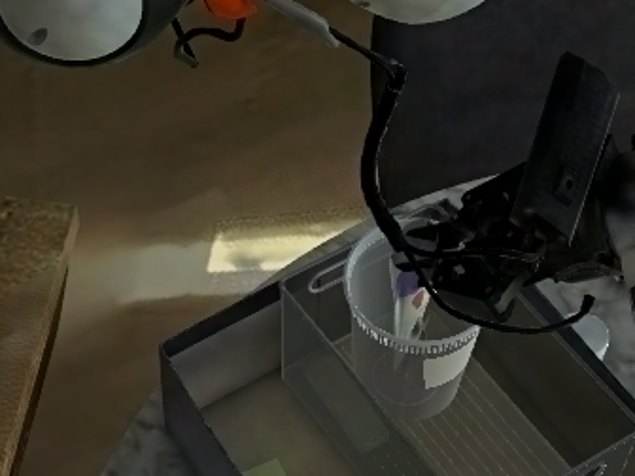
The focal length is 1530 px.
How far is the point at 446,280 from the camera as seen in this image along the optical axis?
1068mm

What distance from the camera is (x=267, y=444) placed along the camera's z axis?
1.212 metres

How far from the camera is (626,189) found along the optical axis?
0.986 meters

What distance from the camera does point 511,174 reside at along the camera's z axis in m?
1.113

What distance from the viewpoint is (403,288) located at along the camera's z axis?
3.649 ft

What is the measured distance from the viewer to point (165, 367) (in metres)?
1.137

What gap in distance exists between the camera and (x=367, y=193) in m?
0.898

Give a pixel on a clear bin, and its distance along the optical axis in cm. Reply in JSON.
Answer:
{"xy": [509, 444], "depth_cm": 121.5}
